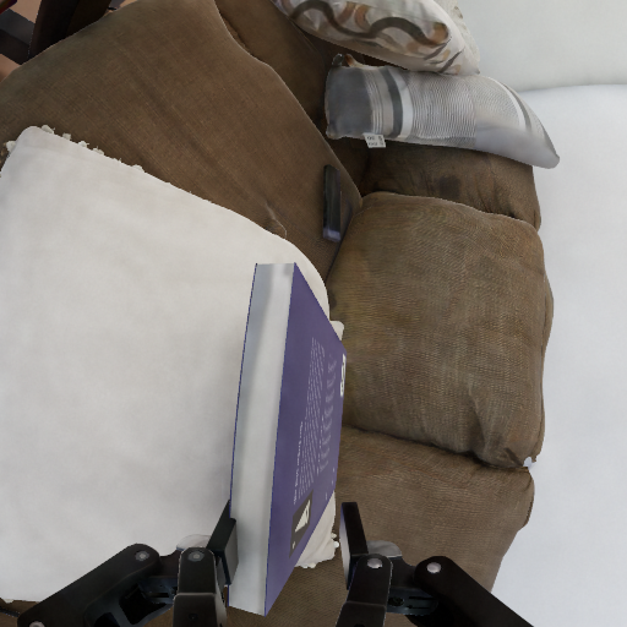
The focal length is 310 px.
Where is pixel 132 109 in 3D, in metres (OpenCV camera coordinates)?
(-0.209, -0.236, 0.258)

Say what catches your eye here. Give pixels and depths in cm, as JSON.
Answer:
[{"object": "purple book", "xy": [293, 374], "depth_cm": 12.8}, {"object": "striped pillow", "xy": [517, 129], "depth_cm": 54.0}, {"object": "black remote control", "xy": [328, 202], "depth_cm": 52.8}]

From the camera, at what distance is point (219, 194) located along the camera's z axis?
37.8 cm

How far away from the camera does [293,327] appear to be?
0.415 feet

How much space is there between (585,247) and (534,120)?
38.9 centimetres

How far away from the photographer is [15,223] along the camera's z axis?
137mm

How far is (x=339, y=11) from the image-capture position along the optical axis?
1.252 feet

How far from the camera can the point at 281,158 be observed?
475 millimetres

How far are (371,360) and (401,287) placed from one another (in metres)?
0.126

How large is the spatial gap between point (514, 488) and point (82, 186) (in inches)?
26.54

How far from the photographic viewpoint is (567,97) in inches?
32.01

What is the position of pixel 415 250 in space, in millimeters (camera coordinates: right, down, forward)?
(176, -109, 503)

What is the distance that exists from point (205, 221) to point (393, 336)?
32.5 centimetres

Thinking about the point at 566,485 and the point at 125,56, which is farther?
the point at 566,485

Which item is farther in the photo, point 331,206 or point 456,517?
point 331,206

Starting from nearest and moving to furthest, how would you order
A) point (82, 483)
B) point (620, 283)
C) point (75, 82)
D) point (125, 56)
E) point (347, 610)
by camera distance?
point (347, 610)
point (82, 483)
point (75, 82)
point (125, 56)
point (620, 283)

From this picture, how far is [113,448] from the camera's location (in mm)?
159

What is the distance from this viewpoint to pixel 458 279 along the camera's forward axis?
1.555ft
